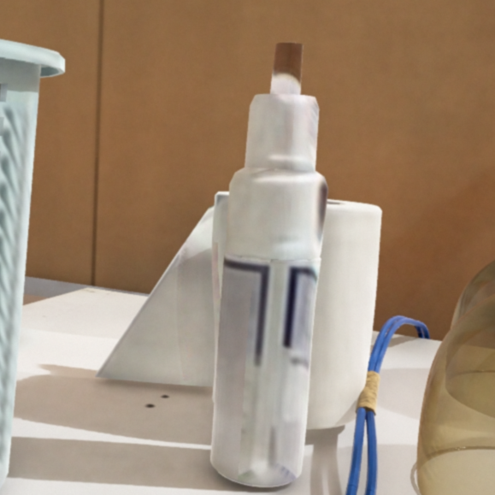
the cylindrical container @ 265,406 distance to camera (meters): 0.237
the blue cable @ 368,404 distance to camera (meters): 0.281
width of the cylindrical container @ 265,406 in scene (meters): 0.032
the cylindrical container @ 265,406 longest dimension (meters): 0.149
